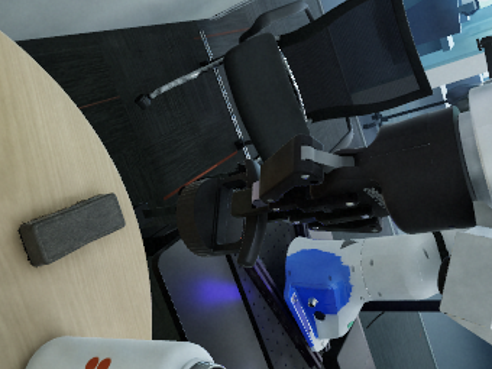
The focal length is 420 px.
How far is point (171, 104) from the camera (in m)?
1.80
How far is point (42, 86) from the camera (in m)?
0.54
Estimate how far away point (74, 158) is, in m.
0.56
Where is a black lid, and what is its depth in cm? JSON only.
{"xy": [211, 235], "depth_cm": 35.8}
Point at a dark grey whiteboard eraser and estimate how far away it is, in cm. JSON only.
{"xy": [102, 220], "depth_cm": 54.1}
